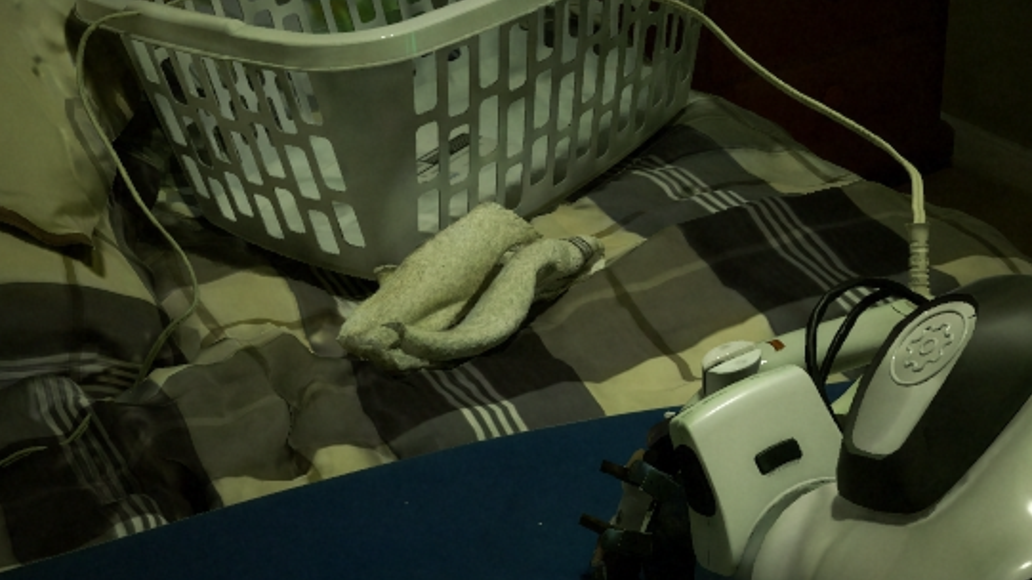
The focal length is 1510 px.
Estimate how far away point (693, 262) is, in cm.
120.2
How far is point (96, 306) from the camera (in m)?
1.16
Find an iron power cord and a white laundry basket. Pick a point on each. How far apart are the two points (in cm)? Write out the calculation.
Iron power cord: pixel (918, 258), depth: about 86.2 cm
White laundry basket: pixel (502, 128), depth: about 127.5 cm
Difference across the image: about 26.7 cm
Depth difference = 127.5 - 86.2 = 41.3 cm
Total distance = sqrt(difference across the image^2 + depth difference^2) = sqrt(26.7^2 + 41.3^2) = 49.2 cm
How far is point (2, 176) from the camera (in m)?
1.16
